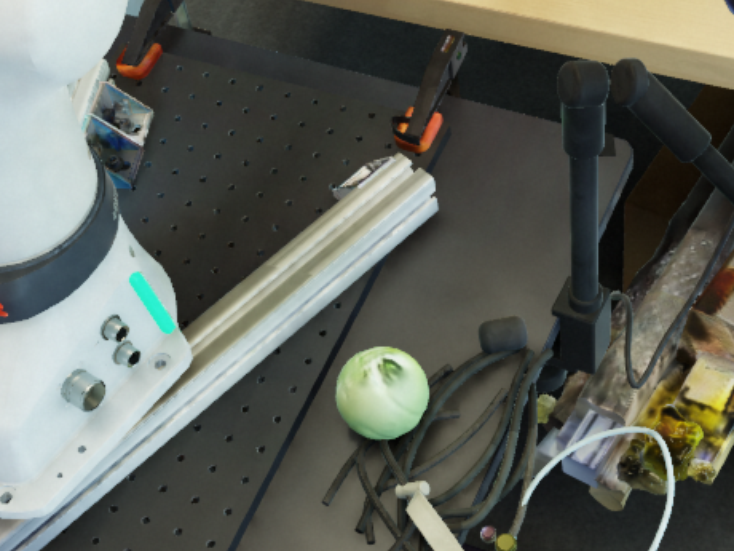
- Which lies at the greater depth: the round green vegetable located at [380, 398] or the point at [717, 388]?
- the point at [717, 388]
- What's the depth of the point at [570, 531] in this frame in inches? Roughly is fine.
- 70in
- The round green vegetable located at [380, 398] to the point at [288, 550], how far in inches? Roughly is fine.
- 5in
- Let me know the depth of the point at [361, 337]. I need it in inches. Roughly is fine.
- 43in
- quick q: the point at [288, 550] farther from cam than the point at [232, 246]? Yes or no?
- no
